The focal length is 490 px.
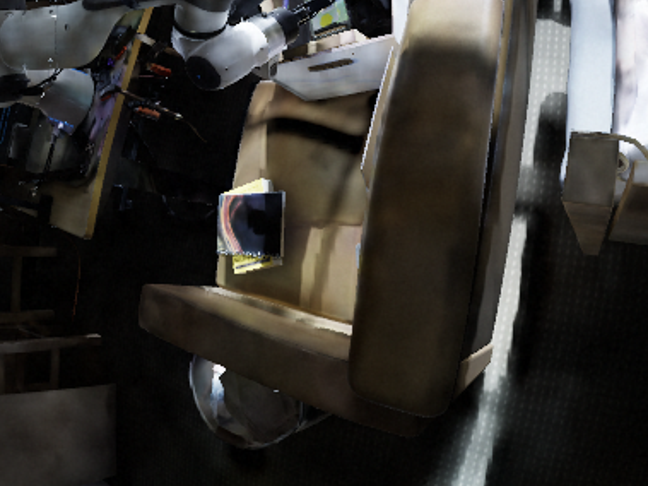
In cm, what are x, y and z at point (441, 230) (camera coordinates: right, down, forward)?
(14.6, -1.5, 59.4)

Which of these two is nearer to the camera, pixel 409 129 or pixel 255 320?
pixel 409 129

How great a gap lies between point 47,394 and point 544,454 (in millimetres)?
1951

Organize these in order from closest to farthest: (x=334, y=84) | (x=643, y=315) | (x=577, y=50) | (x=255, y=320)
(x=577, y=50)
(x=255, y=320)
(x=334, y=84)
(x=643, y=315)

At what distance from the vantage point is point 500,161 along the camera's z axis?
96.5cm

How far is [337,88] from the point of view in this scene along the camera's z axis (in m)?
1.100

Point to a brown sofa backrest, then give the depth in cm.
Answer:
(414, 139), 61.7 cm

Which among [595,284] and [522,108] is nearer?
[522,108]

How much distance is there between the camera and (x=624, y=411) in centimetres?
115.4

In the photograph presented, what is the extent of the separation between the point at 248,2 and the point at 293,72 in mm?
197

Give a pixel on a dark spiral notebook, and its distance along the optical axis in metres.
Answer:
(238, 225), 1.192 metres

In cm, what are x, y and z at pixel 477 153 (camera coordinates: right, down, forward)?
(19.2, -11.1, 58.3)

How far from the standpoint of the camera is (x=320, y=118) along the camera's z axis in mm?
1160

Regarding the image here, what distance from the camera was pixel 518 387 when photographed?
1319 mm

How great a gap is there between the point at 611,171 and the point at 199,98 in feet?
6.501

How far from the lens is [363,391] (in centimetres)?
63.4

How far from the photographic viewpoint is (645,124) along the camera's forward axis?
1.739 feet

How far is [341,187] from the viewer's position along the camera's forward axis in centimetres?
110.6

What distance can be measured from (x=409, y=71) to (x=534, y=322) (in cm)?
96.1
